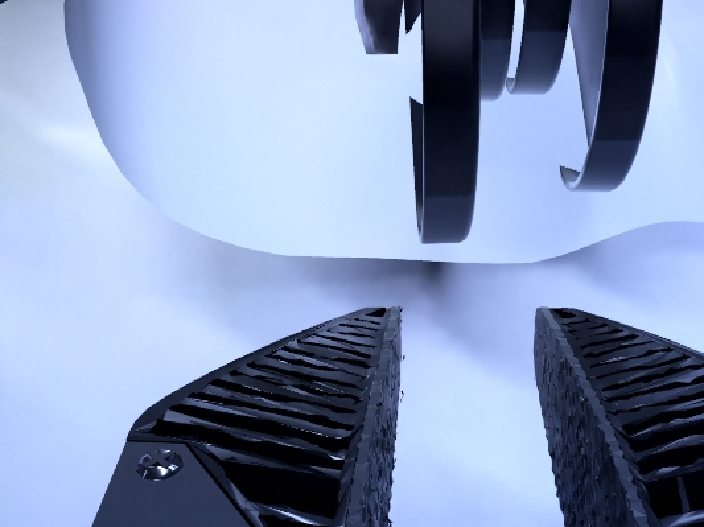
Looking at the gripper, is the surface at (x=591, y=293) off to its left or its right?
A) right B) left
A) right
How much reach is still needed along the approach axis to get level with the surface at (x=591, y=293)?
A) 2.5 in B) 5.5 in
A) 2.5 in
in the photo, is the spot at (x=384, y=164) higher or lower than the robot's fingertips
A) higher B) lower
A) higher
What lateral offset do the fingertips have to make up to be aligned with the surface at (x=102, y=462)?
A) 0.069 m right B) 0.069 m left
B) 0.069 m left
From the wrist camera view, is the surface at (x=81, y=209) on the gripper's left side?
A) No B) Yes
B) Yes
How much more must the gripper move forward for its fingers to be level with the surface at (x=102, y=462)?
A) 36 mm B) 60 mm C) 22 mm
C) 22 mm
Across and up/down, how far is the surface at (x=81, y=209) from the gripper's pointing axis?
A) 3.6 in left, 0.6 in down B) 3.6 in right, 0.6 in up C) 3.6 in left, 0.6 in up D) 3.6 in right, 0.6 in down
A) 3.6 in left, 0.6 in down
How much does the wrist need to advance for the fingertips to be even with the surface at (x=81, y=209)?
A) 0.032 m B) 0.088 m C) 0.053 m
B) 0.088 m
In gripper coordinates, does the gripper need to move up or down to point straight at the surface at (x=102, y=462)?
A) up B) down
B) down
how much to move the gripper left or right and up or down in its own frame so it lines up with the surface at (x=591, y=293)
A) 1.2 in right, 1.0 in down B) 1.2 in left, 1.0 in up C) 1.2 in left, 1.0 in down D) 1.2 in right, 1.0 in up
A) 1.2 in right, 1.0 in down
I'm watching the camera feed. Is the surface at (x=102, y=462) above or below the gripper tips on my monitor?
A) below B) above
A) below
